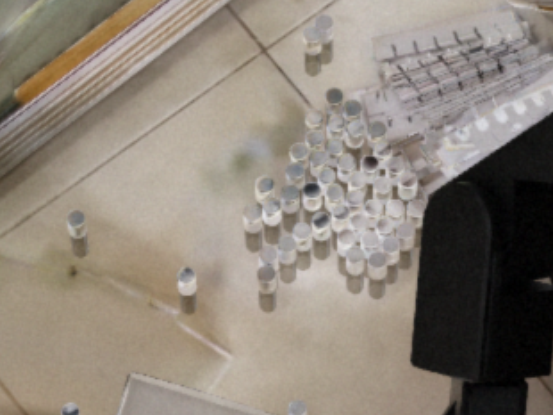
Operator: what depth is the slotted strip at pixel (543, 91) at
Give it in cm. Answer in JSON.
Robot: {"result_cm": 434}
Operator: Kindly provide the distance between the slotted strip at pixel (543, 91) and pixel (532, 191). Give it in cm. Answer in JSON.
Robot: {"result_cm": 47}
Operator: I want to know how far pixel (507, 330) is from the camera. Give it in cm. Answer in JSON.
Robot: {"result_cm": 390}
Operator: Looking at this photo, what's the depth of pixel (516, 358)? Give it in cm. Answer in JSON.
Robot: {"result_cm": 392}
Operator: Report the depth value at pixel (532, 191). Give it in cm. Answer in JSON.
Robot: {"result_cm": 389}
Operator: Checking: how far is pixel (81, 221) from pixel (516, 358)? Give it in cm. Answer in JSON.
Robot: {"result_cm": 54}
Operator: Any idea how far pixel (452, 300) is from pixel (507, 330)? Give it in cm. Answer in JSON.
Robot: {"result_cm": 5}
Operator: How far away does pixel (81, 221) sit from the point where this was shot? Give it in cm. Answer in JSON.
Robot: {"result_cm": 428}
